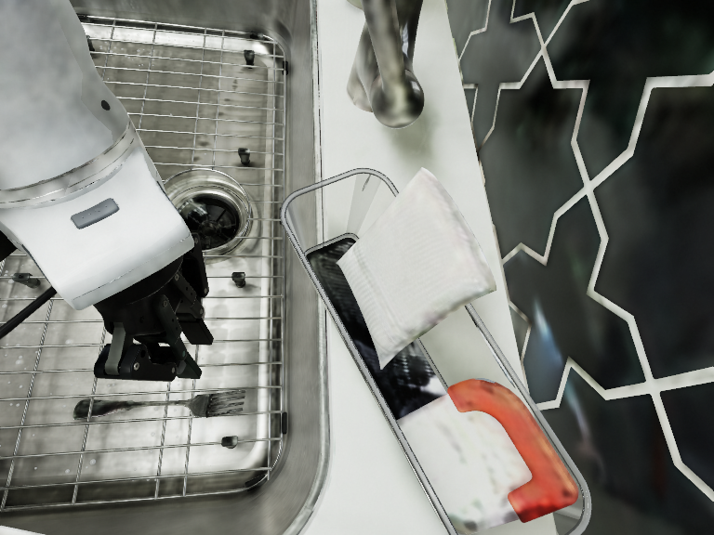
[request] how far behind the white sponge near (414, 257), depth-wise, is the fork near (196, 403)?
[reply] roughly 23 cm
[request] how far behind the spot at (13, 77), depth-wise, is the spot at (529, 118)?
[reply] roughly 12 cm
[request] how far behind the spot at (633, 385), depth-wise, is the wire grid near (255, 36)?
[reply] roughly 49 cm
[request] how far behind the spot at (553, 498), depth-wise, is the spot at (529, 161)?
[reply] roughly 8 cm
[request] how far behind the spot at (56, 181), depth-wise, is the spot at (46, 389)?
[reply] roughly 26 cm
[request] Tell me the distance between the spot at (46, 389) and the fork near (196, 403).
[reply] roughly 17 cm
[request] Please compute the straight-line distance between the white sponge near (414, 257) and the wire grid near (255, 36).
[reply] roughly 62 cm
